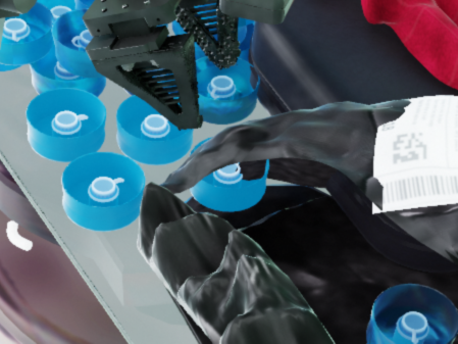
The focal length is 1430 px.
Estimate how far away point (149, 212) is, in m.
0.926
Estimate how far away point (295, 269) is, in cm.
96.6
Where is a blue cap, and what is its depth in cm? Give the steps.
Position in the image: (62, 123)
Edge pixels: (27, 125), (104, 125)
Span in pixels = 104 - 27 = 77 px
True span: about 5.4 cm
Distance = focal length * true span / span in pixels = 1430 * 5.4 / 77 = 100.3 cm
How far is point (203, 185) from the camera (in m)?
0.991
